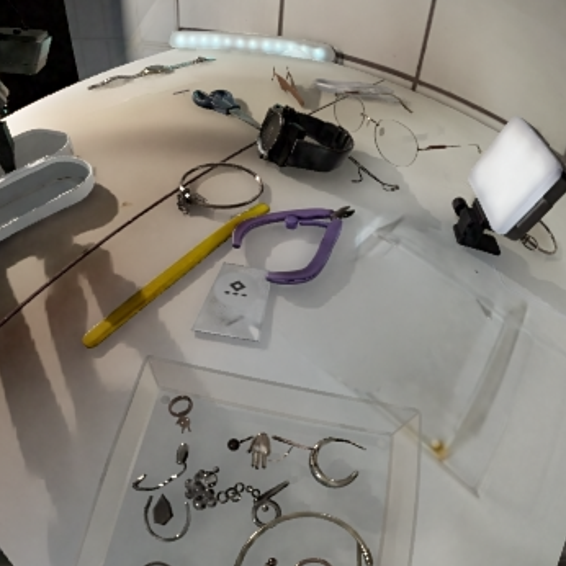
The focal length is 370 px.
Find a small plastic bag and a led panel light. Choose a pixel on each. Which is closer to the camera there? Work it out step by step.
Small plastic bag: pixel (242, 303), depth ≈ 21.4 cm
Led panel light: pixel (525, 177), depth ≈ 17.4 cm
Comparison: 17.4 < 21.4
Answer: led panel light
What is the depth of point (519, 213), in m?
0.18
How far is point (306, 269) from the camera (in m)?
0.22
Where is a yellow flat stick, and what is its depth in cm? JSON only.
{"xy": [151, 287], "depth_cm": 21.9}
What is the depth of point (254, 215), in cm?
25.6
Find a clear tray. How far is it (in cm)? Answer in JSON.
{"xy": [370, 516], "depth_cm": 14.9}
